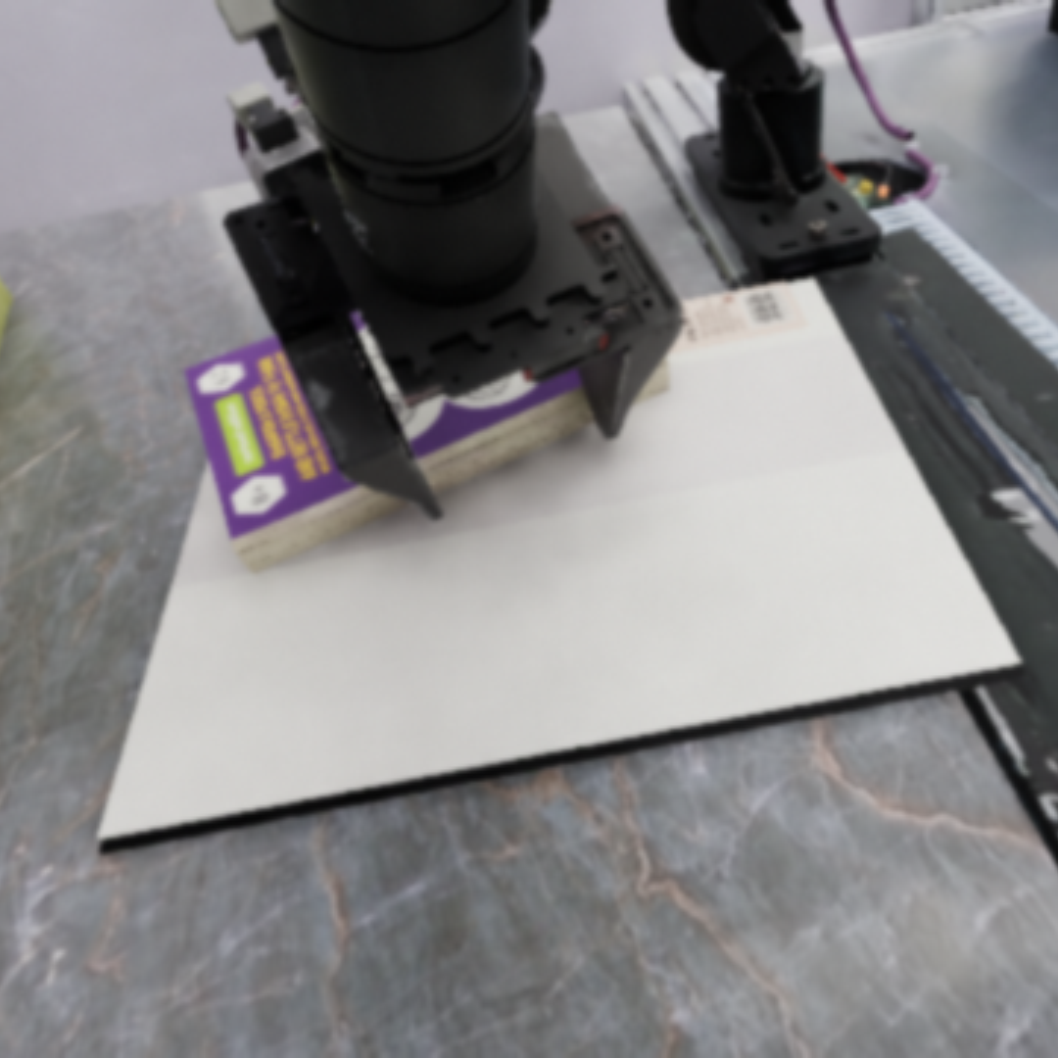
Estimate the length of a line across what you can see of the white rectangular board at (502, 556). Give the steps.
Actual size ~ 30.4 cm
Endpoints: (162, 622), (919, 477)
Size in the image = sqrt((919 - 162)**2 + (622 - 477)**2) = 771 px
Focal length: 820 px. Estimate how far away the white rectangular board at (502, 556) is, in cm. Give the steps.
Distance from the camera = focal length * actual size / size in the image = 820 * 30.4 / 771 = 32.3 cm
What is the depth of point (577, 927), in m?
0.229
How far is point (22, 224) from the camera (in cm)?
74.2
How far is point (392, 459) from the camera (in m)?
0.268
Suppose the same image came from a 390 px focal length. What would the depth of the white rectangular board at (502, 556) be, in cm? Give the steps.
Distance from the camera = focal length * actual size / size in the image = 390 * 30.4 / 771 = 15.4 cm
